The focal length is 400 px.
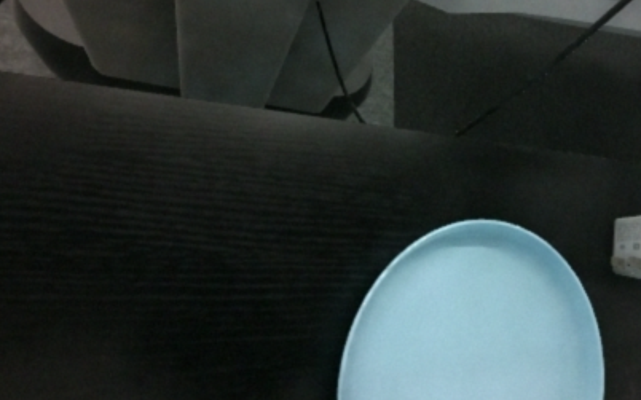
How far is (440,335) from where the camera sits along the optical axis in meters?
0.223

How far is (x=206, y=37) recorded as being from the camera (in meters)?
0.449

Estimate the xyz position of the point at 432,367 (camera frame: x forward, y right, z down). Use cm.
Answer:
(21.8, 6.6, 9.7)

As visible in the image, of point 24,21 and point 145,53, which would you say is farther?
point 24,21

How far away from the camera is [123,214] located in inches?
7.64

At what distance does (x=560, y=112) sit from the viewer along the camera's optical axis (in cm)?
118.2

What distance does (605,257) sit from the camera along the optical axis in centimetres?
27.5

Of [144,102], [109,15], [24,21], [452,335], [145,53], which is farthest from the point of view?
[24,21]

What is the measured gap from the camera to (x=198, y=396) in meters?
0.189

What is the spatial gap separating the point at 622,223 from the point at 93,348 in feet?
1.113

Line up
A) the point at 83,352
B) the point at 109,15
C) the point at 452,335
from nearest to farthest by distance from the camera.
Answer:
the point at 83,352
the point at 452,335
the point at 109,15

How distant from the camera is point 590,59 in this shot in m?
1.258

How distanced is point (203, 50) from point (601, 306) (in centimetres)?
45.9

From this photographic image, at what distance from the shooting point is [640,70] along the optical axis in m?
1.329

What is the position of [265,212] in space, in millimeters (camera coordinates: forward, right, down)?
(211, -26, 7)

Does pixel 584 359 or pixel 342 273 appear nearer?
pixel 342 273

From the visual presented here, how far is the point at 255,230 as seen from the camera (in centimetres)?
20.8

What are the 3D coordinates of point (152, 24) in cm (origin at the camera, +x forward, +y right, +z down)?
(50.8, -18.4, -19.7)

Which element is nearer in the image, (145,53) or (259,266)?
(259,266)

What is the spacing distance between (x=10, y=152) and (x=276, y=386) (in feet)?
0.499

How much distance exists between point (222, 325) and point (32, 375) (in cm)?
7.2

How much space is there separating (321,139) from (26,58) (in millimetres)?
808

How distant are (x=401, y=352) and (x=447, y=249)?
0.218 feet
